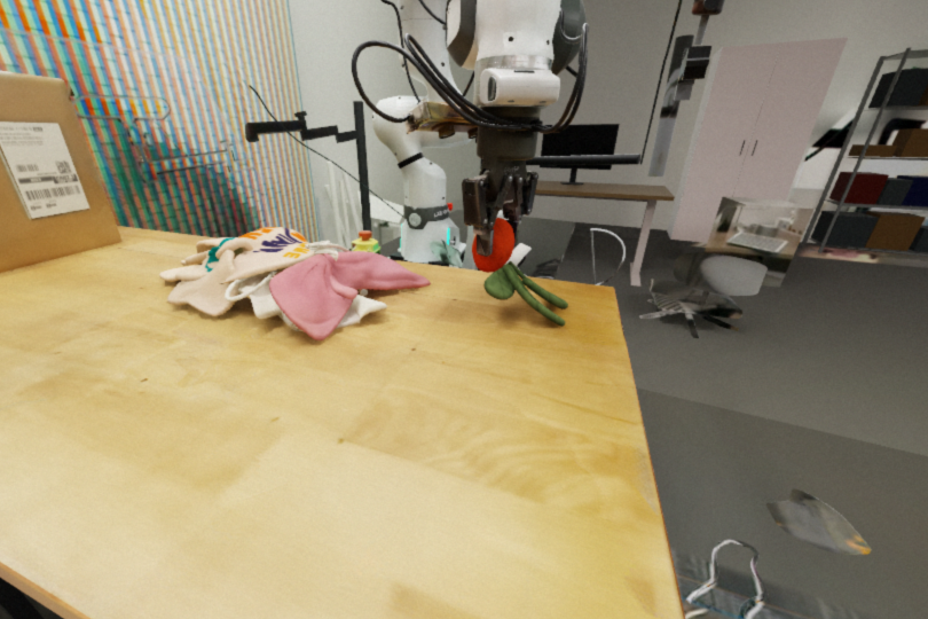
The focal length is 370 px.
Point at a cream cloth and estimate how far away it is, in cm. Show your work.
Location: (264, 250)
Edge pixels: (171, 303), (287, 228)
Span in pixels = √((287 − 171)² + (303 − 228)²) = 138 px
True span ≈ 18.8 cm
Distance from the camera = focal length × true span ÷ span in pixels = 370 × 18.8 ÷ 138 = 50.4 cm
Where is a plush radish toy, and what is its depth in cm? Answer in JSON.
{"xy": [506, 287], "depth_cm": 47.2}
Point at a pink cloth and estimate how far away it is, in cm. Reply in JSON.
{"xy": [320, 291], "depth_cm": 45.4}
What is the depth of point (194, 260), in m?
0.556
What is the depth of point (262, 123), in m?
0.922
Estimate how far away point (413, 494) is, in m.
0.250
